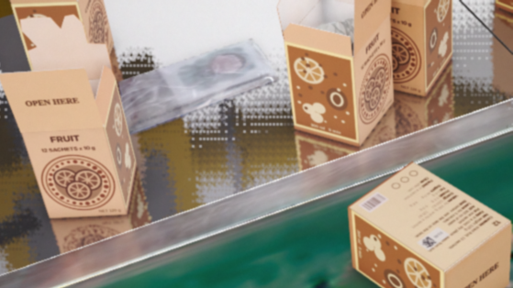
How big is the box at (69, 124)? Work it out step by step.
True size ~ 18.3 cm
Endpoints: (41, 17), (93, 216)
Size in pixels = sqrt((93 - 41)**2 + (216 - 17)**2) = 206 px
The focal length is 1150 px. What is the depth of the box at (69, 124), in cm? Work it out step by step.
Depth = focal length * true size / size in pixels = 1150 * 18.3 / 206 = 102.2 cm
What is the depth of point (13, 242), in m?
1.039
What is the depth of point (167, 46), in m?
1.229
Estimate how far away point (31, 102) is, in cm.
95.3
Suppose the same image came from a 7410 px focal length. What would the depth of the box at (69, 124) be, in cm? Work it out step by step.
Depth = focal length * true size / size in pixels = 7410 * 18.3 / 206 = 658.3 cm
